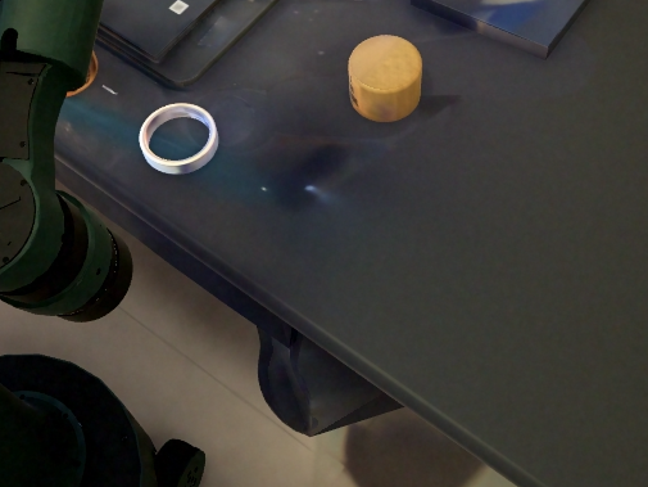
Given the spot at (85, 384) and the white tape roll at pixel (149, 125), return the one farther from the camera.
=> the spot at (85, 384)
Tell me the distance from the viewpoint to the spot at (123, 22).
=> 114.0cm
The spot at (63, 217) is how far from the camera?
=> 54.4cm
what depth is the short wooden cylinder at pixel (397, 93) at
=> 103.6cm
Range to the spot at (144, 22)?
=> 113.8cm
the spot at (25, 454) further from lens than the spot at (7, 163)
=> yep
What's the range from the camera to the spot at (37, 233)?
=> 51.1cm
